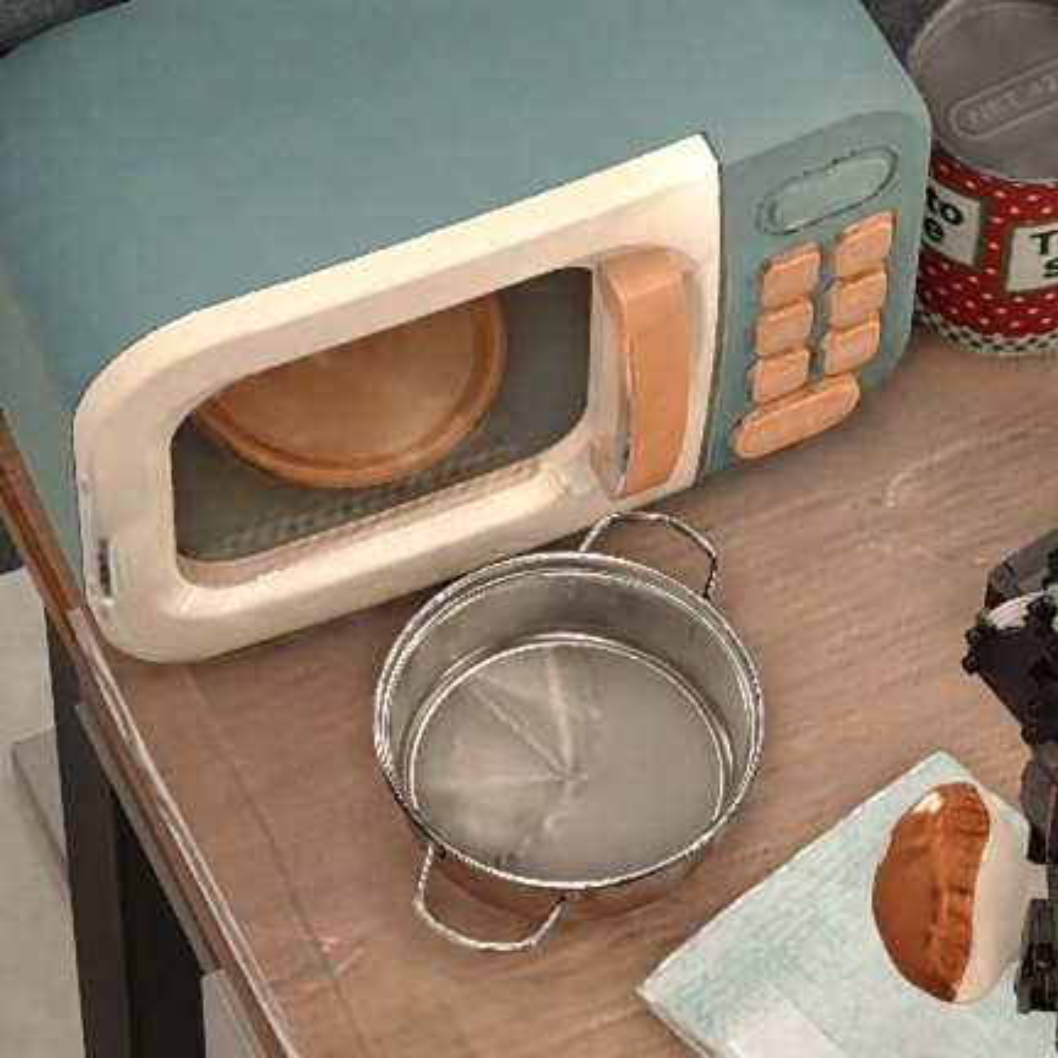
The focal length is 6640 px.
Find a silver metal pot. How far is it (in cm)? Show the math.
Location: (615, 782)
Endpoints: (389, 790), (756, 670)
Span in pixels = sqrt((756 - 389)^2 + (790 - 670)^2) = 386 px
True span: about 10.1 cm
Distance = focal length * true span / span in pixels = 6640 * 10.1 / 386 = 173.7 cm
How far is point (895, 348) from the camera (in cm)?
177.7
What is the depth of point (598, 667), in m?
1.75
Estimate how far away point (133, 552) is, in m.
1.68
